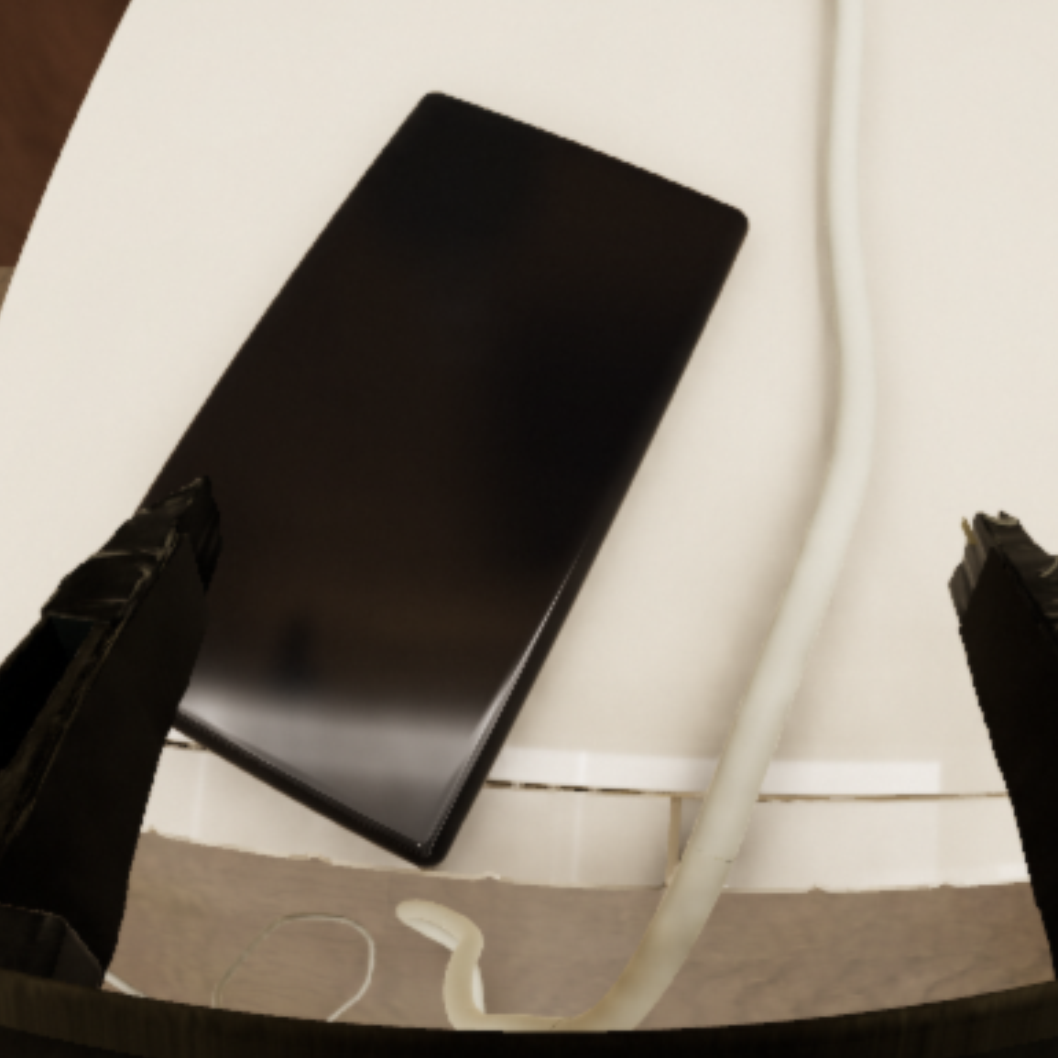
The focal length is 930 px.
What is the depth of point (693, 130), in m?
0.20
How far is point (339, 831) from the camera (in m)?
0.14
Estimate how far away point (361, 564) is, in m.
0.15
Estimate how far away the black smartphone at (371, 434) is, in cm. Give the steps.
Actual size ≈ 7.5 cm
Edge pixels: (228, 363), (601, 549)
Size in the image = √((601 − 228)² + (549 − 363)²) = 417 px
Distance = focal length × actual size / size in the image = 930 × 7.5 / 417 = 16.7 cm
